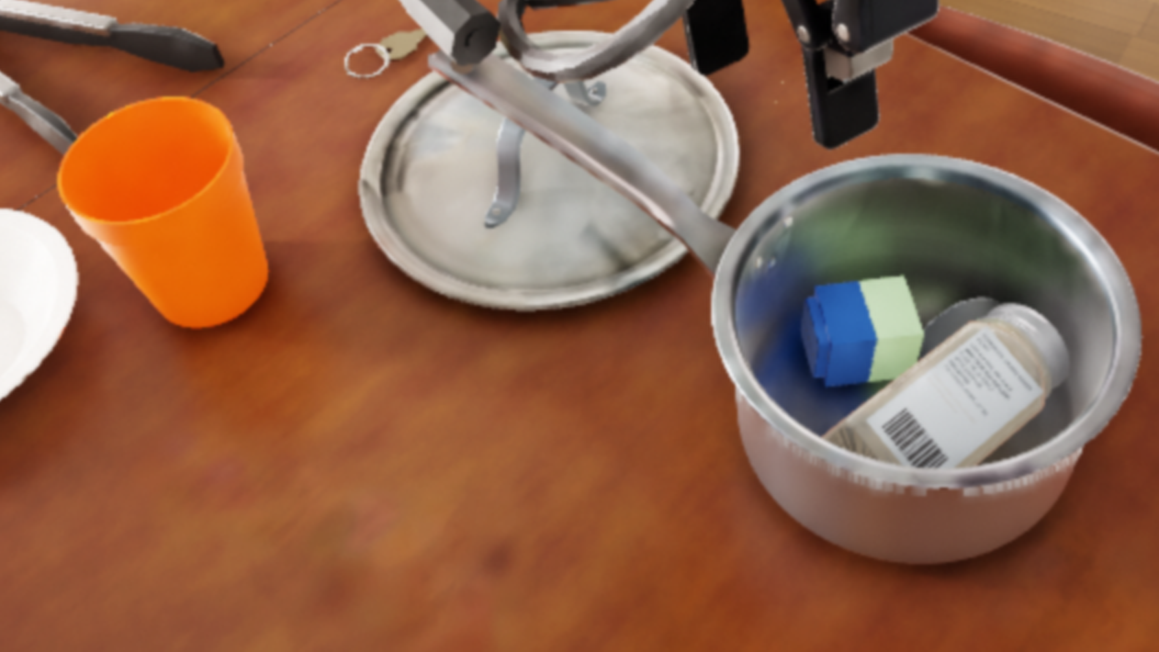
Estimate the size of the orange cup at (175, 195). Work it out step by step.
Real span ≈ 10.9 cm
Endpoints: (103, 117), (263, 290)
Apparent span = sqrt((263 - 103)^2 + (290 - 117)^2) = 236 px
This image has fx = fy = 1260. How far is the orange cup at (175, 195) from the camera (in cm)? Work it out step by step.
Depth = focal length * real span / apparent span = 1260 * 10.9 / 236 = 58.2 cm
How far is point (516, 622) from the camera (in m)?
0.49
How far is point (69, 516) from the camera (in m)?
0.55
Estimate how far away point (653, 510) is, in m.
0.52
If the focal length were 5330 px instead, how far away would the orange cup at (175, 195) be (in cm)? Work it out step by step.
Depth = focal length * real span / apparent span = 5330 * 10.9 / 236 = 246.2 cm
